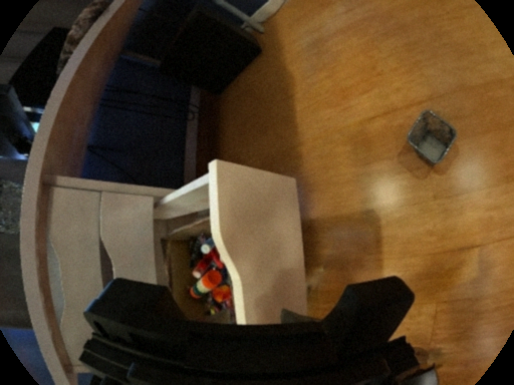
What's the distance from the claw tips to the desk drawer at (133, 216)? 0.286 meters.
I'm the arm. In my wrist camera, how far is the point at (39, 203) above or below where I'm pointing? Up by 0.060 meters.
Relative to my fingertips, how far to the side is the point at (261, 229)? Right by 0.008 meters.
